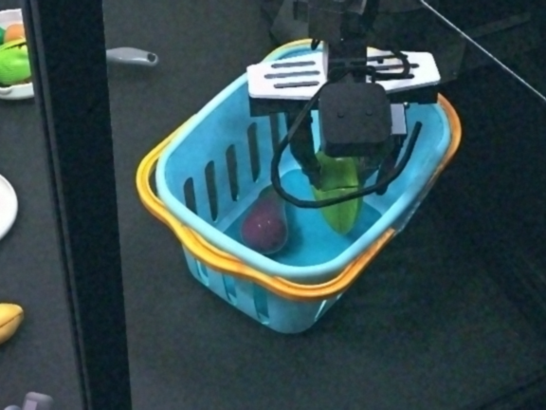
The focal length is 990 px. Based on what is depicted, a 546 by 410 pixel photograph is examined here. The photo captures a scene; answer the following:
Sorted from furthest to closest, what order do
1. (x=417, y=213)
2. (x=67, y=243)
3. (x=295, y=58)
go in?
(x=417, y=213) → (x=295, y=58) → (x=67, y=243)

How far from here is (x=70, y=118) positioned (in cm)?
31.7

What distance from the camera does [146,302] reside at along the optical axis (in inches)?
33.58

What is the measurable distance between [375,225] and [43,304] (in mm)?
297

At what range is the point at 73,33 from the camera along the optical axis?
30.1cm

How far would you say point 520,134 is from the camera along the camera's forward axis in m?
1.02

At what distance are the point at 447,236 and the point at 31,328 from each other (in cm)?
38.6

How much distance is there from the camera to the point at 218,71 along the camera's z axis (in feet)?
3.44

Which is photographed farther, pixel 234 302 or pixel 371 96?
pixel 234 302

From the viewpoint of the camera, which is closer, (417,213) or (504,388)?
(504,388)

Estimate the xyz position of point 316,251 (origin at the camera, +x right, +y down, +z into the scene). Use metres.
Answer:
(0.039, 0.042, 0.899)

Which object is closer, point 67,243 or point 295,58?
point 67,243

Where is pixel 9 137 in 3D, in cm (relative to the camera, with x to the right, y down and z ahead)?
(-25.9, -6.7, 96.5)

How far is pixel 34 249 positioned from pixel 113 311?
1.620ft

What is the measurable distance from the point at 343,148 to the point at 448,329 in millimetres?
241

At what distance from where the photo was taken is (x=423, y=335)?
85.2 centimetres

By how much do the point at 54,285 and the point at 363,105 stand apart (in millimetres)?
330

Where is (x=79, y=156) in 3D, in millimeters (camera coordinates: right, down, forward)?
(-67, -17, 341)

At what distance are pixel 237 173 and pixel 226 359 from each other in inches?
6.96

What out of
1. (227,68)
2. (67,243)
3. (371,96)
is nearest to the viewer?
(67,243)

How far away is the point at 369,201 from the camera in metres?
0.94

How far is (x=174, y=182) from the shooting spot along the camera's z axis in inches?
31.95

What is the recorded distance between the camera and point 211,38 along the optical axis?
108.1cm
